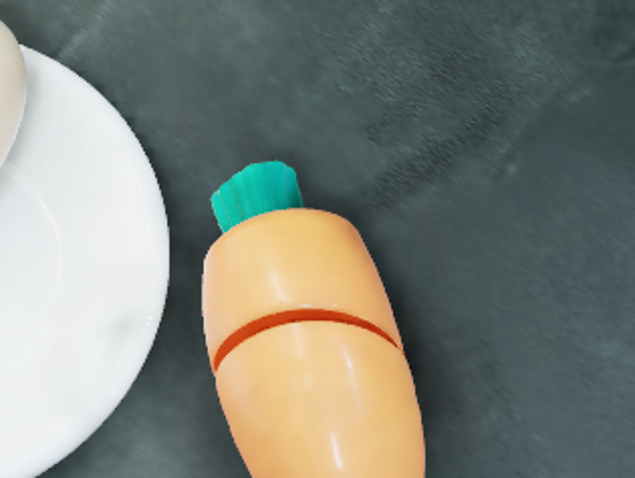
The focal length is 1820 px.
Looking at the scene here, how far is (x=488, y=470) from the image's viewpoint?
0.353 metres

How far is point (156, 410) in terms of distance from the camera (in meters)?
0.356

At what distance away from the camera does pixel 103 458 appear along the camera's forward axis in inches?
13.88

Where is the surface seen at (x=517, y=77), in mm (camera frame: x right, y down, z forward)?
(42, -34, 383)

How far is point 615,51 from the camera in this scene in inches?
15.18

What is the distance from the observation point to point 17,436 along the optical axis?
345 millimetres

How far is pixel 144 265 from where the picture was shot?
35.6cm

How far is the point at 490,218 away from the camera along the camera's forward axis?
37.2 cm

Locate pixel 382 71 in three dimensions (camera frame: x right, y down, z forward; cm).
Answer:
(1.4, -3.5, 38.3)

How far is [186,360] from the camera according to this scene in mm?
360

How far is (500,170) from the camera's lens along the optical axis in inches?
14.78

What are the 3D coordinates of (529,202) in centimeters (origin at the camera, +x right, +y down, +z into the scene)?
(4.4, -0.7, 37.3)
